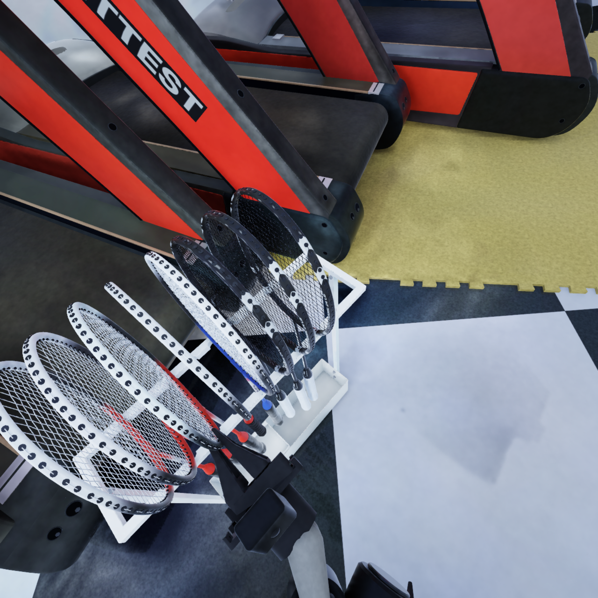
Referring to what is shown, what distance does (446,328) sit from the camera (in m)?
1.09

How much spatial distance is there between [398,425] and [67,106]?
3.959ft

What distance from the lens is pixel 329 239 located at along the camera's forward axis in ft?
3.62

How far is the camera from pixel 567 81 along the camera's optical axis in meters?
1.30

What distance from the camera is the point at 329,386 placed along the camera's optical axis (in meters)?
1.03

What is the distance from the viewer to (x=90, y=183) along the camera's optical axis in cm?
145.0

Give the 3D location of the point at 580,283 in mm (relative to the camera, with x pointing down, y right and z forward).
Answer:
(-52, 968, 1109)

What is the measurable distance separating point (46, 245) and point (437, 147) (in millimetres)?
1730

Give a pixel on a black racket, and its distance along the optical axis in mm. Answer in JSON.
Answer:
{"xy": [272, 207], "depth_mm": 324}

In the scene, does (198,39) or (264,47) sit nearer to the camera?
(198,39)

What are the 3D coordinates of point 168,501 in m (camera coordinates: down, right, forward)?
(0.215, -0.138, 0.340)

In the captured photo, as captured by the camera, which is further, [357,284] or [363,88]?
[363,88]

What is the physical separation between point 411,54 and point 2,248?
1863mm

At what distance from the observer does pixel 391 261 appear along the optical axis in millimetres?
1255

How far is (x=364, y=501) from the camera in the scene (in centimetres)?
85.2

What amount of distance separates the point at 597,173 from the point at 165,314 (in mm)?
1818

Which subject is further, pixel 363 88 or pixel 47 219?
pixel 363 88

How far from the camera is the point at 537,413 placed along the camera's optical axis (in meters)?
0.92
